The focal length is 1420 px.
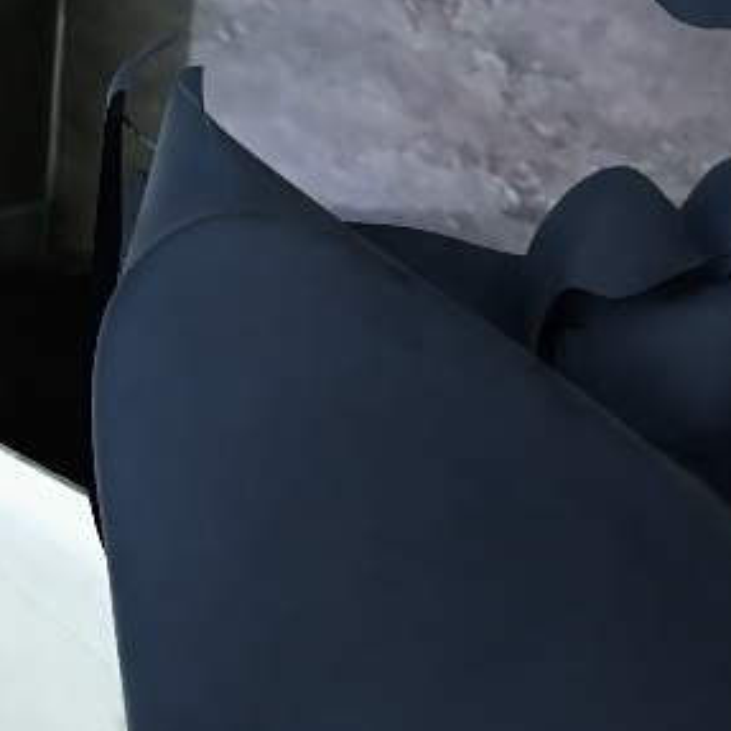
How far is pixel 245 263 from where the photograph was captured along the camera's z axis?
0.15 m

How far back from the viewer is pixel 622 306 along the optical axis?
0.675 feet

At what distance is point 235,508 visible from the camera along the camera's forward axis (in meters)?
0.15

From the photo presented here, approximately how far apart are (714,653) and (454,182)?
1.33m

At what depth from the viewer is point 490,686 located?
0.14m

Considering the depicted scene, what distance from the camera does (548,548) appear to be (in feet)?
0.47

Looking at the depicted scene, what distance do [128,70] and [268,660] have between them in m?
0.10

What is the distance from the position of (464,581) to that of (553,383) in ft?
0.08

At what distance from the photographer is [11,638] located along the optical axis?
1295mm

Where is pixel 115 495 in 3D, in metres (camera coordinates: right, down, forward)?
(-0.026, 0.014, 0.155)

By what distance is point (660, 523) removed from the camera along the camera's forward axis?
0.15 meters

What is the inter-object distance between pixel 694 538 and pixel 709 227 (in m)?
0.08

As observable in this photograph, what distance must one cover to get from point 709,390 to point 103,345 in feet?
0.29

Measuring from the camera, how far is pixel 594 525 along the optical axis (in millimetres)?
146

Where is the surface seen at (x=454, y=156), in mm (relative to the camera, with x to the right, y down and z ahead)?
(92, -212, 1449)

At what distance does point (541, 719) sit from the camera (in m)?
0.14

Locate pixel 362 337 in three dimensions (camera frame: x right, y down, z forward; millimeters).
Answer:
(0, -3, 147)
